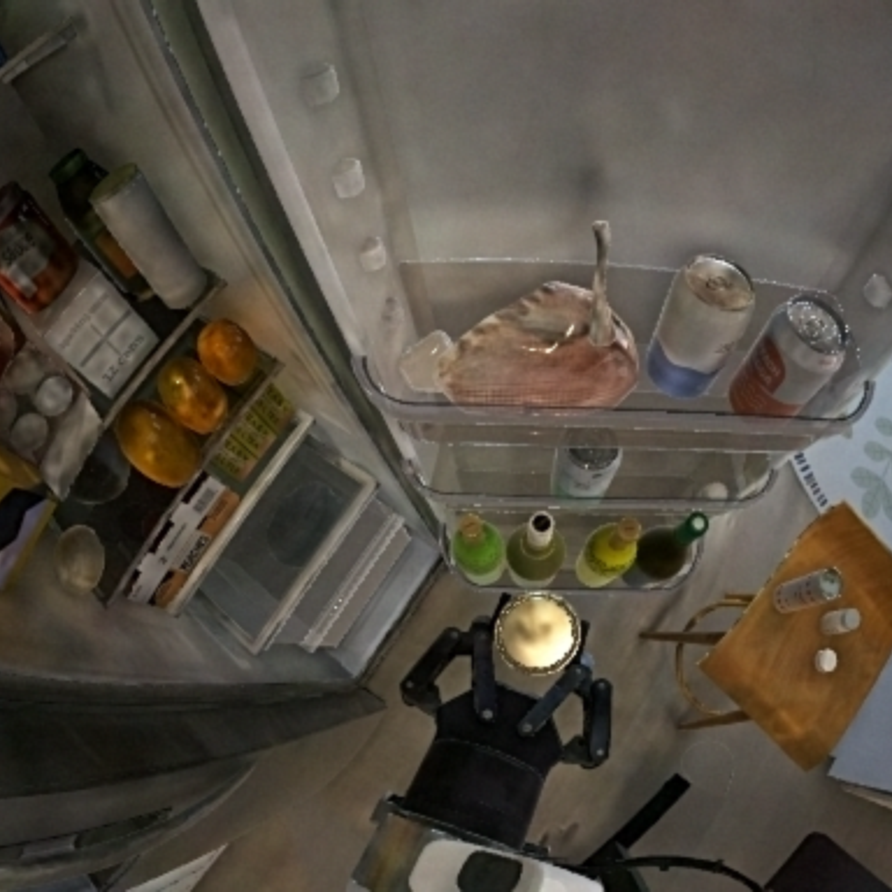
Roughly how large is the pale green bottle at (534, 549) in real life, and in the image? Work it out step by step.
Physical size ≈ 8.3 cm
Edges: (514, 529), (557, 572)
Apparent size = √((557 − 514)² + (572 − 529)²) = 61 px
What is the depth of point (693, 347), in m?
0.330
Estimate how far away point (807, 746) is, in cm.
63.8
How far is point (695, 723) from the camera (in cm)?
105.9
